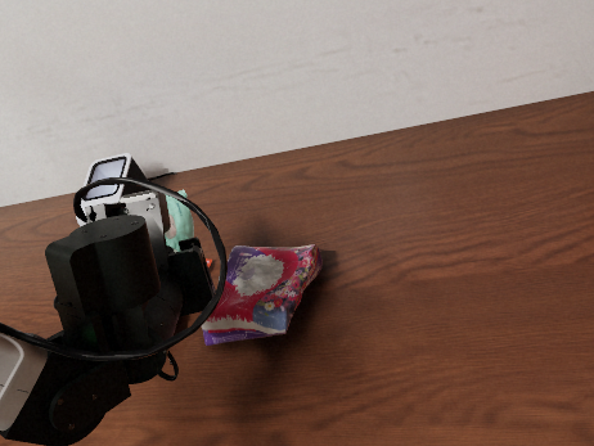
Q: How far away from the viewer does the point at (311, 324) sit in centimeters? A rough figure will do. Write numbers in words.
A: sixty-four centimetres
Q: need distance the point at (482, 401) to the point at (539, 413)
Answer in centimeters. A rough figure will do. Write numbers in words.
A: five centimetres
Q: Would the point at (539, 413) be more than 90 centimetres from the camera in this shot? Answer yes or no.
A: no
